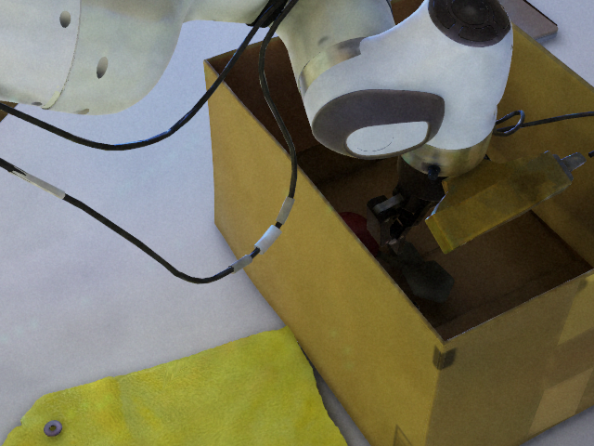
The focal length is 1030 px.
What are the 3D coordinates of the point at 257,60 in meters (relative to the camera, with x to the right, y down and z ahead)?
(-0.045, -0.185, 1.181)

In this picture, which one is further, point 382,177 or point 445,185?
point 382,177

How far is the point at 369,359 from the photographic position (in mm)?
1015

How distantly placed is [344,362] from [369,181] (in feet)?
1.212

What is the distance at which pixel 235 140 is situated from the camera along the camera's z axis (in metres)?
1.147

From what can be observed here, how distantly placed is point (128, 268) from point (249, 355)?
0.666 ft

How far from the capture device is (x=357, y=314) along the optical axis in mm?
1003

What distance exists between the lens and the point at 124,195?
1362 mm

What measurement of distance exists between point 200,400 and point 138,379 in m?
0.075

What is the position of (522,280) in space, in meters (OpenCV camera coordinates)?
(0.280, 0.071, 1.261)

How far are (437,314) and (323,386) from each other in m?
0.173

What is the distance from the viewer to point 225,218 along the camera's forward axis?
50.35 inches

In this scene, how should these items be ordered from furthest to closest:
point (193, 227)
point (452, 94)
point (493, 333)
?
1. point (193, 227)
2. point (493, 333)
3. point (452, 94)

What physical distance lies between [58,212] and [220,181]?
9.24 inches

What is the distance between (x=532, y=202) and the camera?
0.934 meters

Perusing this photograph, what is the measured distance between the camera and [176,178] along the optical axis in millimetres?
1387

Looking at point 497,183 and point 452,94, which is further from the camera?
point 497,183

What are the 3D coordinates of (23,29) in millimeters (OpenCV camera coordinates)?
(-177, -125, 679)

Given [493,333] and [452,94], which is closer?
[452,94]

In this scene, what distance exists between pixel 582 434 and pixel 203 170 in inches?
23.95

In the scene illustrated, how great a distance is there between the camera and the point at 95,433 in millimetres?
1097

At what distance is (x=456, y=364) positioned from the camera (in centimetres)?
89.3

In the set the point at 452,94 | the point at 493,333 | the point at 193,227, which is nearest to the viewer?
the point at 452,94
